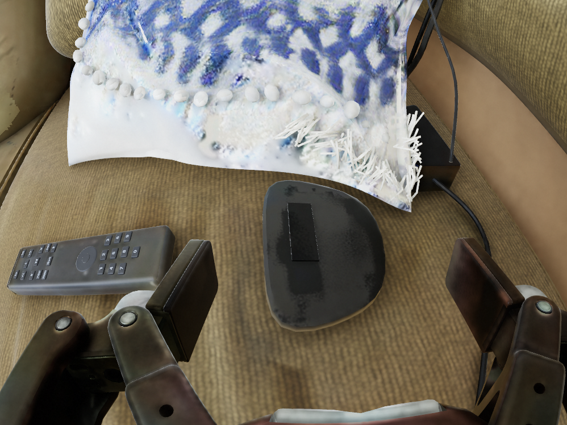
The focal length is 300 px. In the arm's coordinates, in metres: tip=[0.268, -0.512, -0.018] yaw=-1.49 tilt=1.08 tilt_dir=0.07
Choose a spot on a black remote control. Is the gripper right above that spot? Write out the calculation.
Black remote control: at (87, 259)
Spot straight below the gripper: (326, 289)
Gap right in the image ≈ -0.167 m
Gap up in the image ≈ 0.018 m
Image right, in the arm's axes = (cos(yaw), sin(yaw)) = (cos(-1.49), sin(-1.49)) = (0.081, -0.997)
Image up, in the arm's axes = (-sin(yaw), cos(yaw)) = (0.997, 0.081)
Move = gap right · image right + gap up · image up = -0.167 · (0.081, -0.997) + 0.018 · (0.997, 0.081) = (0.004, 0.168) m
Target = tip + move = (0.268, -0.512) + (0.004, 0.168) = (0.272, -0.344) m
Length of the move = √(0.004² + 0.168²) = 0.168 m
Lined up (within 0.02 m)? 0.168 ≥ 0.02, so no
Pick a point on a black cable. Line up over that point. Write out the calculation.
Black cable: at (438, 8)
Spot straight below the gripper: (326, 289)
Gap right in the image ≈ 0.108 m
Gap up in the image ≈ 0.213 m
Image right, in the arm's axes = (cos(yaw), sin(yaw)) = (cos(-1.49), sin(-1.49)) = (0.081, -0.997)
Image up, in the arm's axes = (-sin(yaw), cos(yaw)) = (0.997, 0.081)
Move = gap right · image right + gap up · image up = 0.108 · (0.081, -0.997) + 0.213 · (0.997, 0.081) = (0.221, -0.090) m
Target = tip + move = (0.268, -0.512) + (0.221, -0.090) = (0.489, -0.602) m
Length of the move = √(0.221² + (-0.090)²) = 0.239 m
Lined up before the move (within 0.02 m)? 0.239 ≥ 0.02, so no
